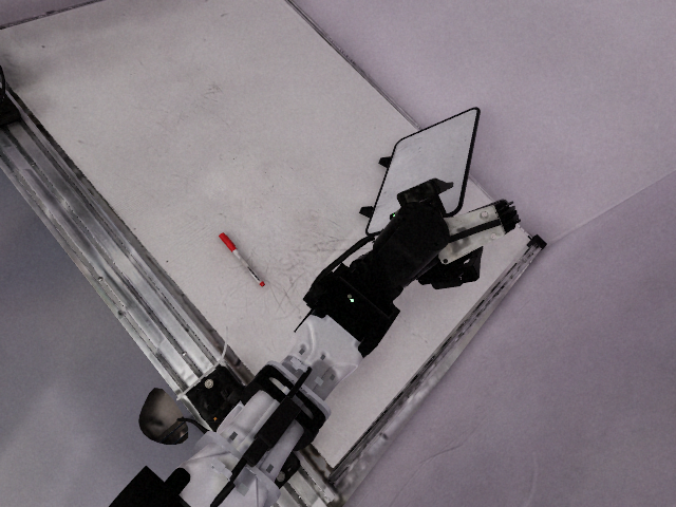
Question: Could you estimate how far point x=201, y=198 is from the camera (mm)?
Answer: 803

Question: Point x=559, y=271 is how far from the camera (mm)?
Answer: 772

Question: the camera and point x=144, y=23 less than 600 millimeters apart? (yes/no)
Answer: no

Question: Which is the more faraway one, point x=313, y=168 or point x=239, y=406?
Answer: point x=313, y=168

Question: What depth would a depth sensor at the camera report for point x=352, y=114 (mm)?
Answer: 1001

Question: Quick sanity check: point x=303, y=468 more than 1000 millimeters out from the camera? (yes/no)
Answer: no

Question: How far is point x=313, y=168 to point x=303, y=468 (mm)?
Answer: 596

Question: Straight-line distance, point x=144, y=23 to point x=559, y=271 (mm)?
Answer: 1071

